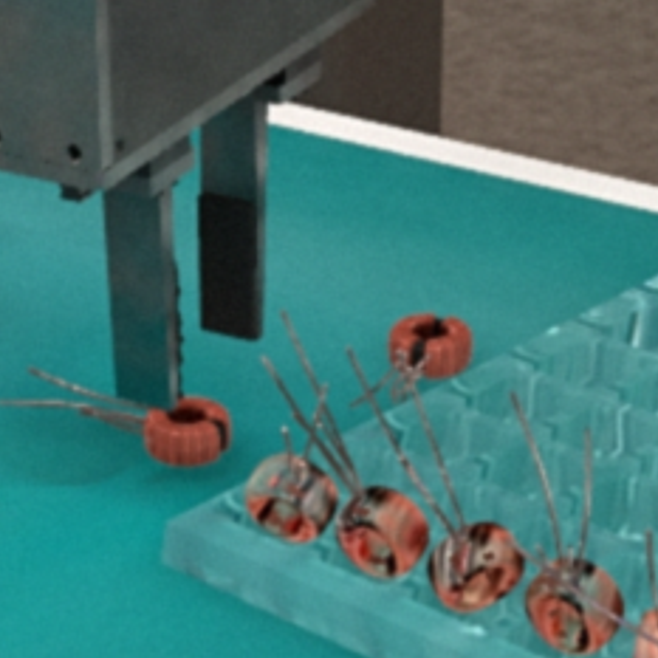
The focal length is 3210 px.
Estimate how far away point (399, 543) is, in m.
0.918
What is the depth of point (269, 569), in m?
0.927
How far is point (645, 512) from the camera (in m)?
0.957
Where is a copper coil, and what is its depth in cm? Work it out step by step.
Position in the image: (179, 439)
Endpoints: (11, 401), (231, 439)
Apparent size = sqrt((231 - 11)^2 + (439 - 401)^2) = 223 px
Actual size ≈ 7.3 cm
Depth = focal length * actual size / apparent size = 3210 * 7.3 / 223 = 105.1 cm
